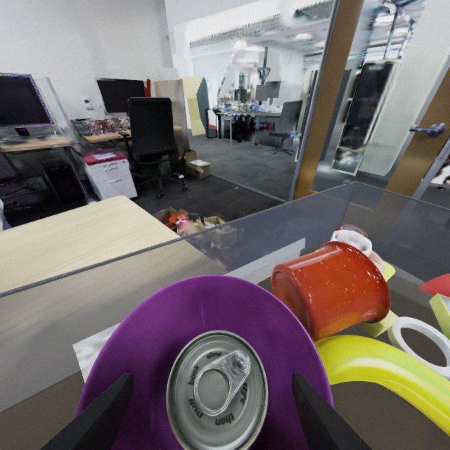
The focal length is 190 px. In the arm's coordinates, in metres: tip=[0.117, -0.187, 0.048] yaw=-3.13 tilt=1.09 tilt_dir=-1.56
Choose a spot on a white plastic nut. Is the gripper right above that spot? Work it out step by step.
White plastic nut: pixel (362, 243)
Spot straight below the gripper: (213, 383)
Error right in the image ≈ 0.233 m
Error up in the image ≈ 0.197 m
Image right, in the arm's axes = (cos(yaw), sin(yaw)) = (cos(-3.13), sin(-3.13)) = (-1.000, -0.012)
Image up, in the arm's axes = (-sin(yaw), cos(yaw)) = (0.012, -1.000)
Move = error right × image right + error up × image up = 0.233 × (-1.000, -0.012) + 0.197 × (0.012, -1.000) = (-0.231, -0.200) m
Goal = tip + move = (0.117, -0.187) + (-0.231, -0.200) = (-0.114, -0.387) m
Length of the move = √((-0.231)² + (-0.200)²) = 0.306 m
Lined up (within 0.02 m)? 0.306 ≥ 0.02, so no
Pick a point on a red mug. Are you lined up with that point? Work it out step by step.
Red mug: pixel (356, 296)
Spot straight below the gripper: (213, 383)
Error right in the image ≈ 0.128 m
Error up in the image ≈ 0.068 m
Image right, in the arm's axes = (cos(yaw), sin(yaw)) = (cos(-3.13), sin(-3.13)) = (-1.000, -0.012)
Image up, in the arm's axes = (-sin(yaw), cos(yaw)) = (0.012, -1.000)
Move = error right × image right + error up × image up = 0.128 × (-1.000, -0.012) + 0.068 × (0.012, -1.000) = (-0.127, -0.070) m
Goal = tip + move = (0.117, -0.187) + (-0.127, -0.070) = (-0.010, -0.257) m
Length of the move = √((-0.127)² + (-0.070)²) = 0.145 m
Lined up (within 0.02 m)? 0.145 ≥ 0.02, so no
